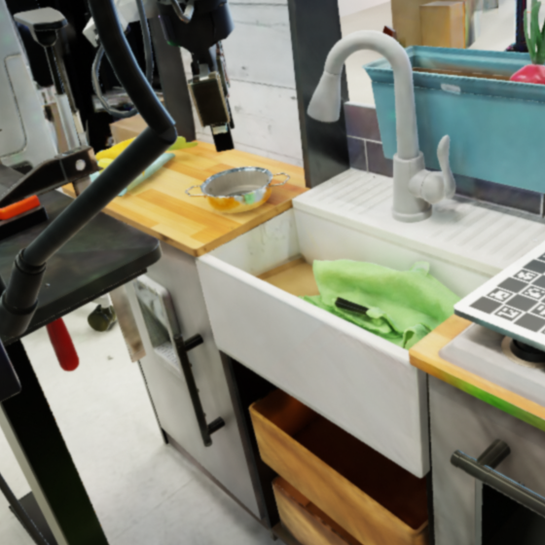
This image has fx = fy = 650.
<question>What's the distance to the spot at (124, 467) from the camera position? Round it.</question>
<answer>129 centimetres</answer>
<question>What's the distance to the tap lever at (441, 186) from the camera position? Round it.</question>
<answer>72 centimetres</answer>
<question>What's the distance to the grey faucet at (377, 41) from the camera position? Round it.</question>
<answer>68 centimetres</answer>
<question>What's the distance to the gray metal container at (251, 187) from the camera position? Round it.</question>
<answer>93 centimetres</answer>
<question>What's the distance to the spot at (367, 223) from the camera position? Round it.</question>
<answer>78 centimetres</answer>
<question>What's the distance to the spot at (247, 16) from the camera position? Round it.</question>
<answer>92 centimetres</answer>
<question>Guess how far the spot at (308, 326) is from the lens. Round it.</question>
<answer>68 centimetres</answer>
